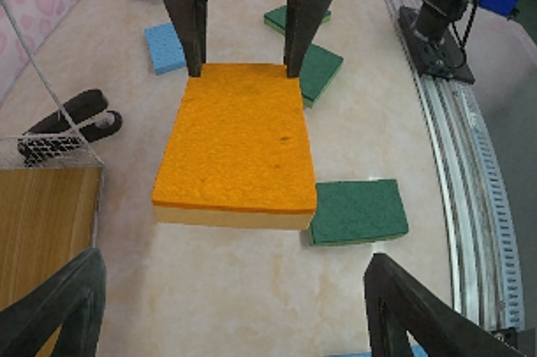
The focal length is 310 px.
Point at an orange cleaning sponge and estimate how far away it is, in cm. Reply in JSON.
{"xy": [226, 160], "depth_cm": 13.5}
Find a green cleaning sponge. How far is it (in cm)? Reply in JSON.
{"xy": [374, 211], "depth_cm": 32.1}
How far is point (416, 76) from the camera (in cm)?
47.1
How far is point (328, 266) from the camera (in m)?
0.308
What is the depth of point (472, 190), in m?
0.354
